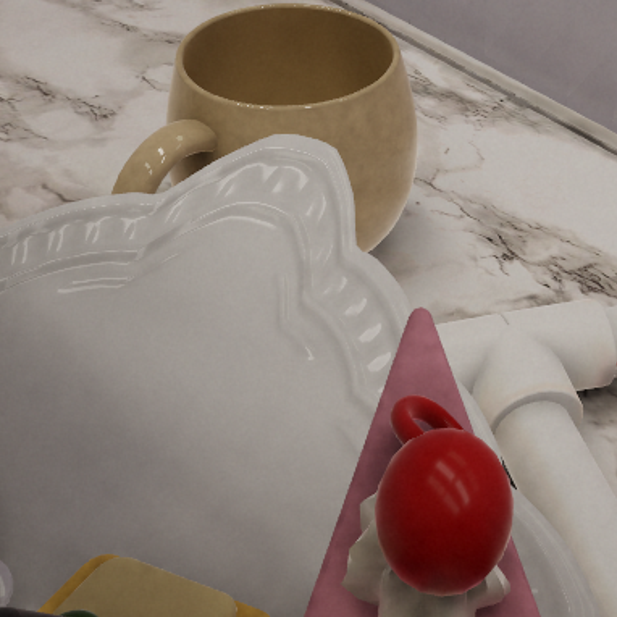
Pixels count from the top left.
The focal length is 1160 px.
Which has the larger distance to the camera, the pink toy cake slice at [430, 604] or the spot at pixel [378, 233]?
The spot at pixel [378, 233]
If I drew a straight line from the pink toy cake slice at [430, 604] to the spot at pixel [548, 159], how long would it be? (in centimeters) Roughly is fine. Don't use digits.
Forty-six centimetres
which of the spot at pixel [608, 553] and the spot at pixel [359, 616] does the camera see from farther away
The spot at pixel [608, 553]
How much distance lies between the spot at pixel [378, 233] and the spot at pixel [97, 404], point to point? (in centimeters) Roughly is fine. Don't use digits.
Twenty-four centimetres
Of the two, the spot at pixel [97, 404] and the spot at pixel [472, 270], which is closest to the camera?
The spot at pixel [97, 404]
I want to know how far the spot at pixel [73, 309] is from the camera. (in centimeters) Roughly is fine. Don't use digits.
Twenty-five centimetres
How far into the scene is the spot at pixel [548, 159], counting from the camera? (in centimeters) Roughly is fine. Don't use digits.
Fifty-four centimetres
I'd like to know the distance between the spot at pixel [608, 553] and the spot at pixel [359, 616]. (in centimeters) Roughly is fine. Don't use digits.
Twenty-three centimetres
